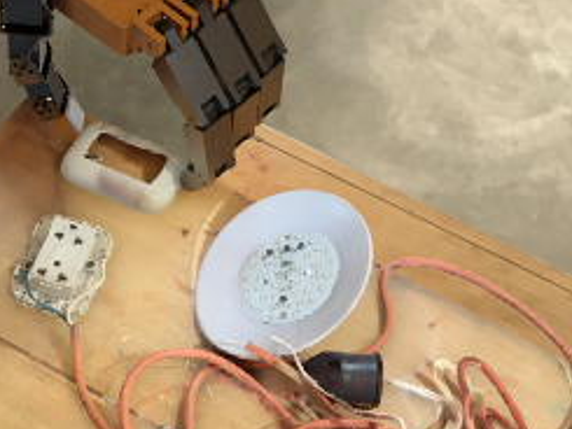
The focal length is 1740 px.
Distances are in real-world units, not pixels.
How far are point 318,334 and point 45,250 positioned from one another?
0.753 ft

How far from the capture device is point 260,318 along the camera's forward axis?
1.359m

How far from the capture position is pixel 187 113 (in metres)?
1.370

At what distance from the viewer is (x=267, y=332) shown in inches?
53.15

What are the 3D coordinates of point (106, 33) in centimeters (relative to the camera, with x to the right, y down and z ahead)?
(-14.2, -14.3, 137.0)

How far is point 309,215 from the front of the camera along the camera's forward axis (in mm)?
1392

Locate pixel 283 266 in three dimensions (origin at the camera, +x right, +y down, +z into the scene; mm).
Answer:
(-2, 41, 1377)

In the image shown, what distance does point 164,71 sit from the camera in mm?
1356

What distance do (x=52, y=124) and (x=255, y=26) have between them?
0.644 feet

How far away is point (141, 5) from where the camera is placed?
53.63 inches

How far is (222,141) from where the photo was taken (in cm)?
140.0

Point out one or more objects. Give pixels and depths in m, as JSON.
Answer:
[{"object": "white outlet cover plate", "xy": [162, 194], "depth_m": 1.435}, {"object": "black lamp holder", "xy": [332, 374], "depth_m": 1.313}, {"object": "white round led lamp", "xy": [276, 276], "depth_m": 1.375}]

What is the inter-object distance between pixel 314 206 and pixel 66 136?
22.8 cm

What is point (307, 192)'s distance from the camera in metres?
1.397
